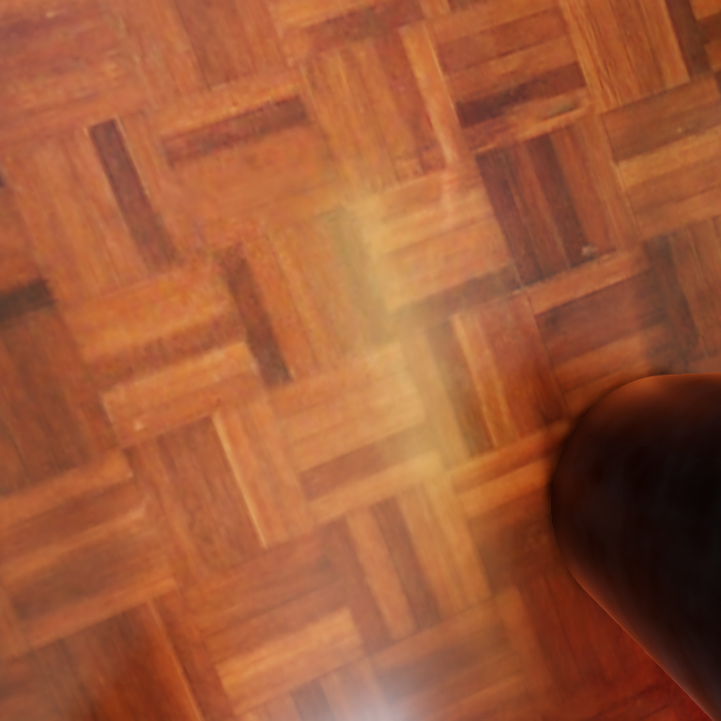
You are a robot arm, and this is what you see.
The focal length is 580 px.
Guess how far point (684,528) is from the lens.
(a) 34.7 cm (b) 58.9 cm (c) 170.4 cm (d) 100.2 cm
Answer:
a
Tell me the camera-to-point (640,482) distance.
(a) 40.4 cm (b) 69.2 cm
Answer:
a
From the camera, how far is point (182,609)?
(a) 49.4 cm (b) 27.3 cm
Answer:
a
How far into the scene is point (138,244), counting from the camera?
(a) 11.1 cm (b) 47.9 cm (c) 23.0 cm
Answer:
b
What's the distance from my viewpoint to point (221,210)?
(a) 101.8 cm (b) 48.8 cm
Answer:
b
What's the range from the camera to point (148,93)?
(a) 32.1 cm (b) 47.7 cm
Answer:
b
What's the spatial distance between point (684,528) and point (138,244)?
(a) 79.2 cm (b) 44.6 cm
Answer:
b
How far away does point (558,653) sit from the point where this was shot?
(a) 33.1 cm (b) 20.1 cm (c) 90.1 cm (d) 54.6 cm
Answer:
d
